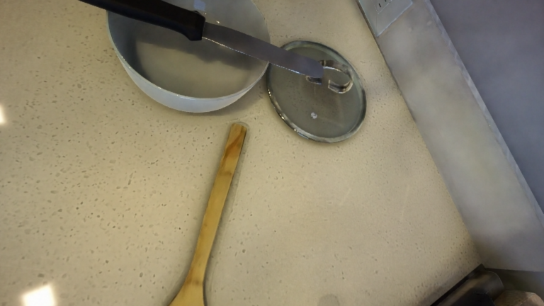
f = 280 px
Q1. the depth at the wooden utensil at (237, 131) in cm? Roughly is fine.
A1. 36

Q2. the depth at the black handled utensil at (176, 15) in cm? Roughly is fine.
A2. 29

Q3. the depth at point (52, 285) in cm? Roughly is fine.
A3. 26

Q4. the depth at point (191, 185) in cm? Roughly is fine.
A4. 33

